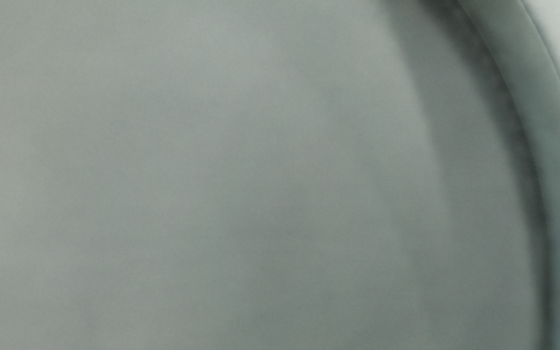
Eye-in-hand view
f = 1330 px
Q: What's the z-distance of the spot at (231, 205) from the camera?
[a] 78 mm
[b] 141 mm
[c] 24 mm
[d] 44 mm
A: [a]
Q: What's the z-distance of the spot at (142, 269) from the camera?
[a] 40 mm
[b] 77 mm
A: [b]
Q: What's the z-distance of the spot at (281, 61) from the camera?
[a] 80 mm
[b] 47 mm
A: [a]
Q: What's the z-distance of the spot at (416, 151) from the camera?
[a] 119 mm
[b] 80 mm
A: [b]
Q: What's the z-distance of the spot at (101, 257) from the camera?
[a] 160 mm
[b] 332 mm
[c] 77 mm
A: [c]
Q: What's the z-distance of the spot at (348, 35) from the camera?
[a] 81 mm
[b] 56 mm
[c] 39 mm
A: [a]
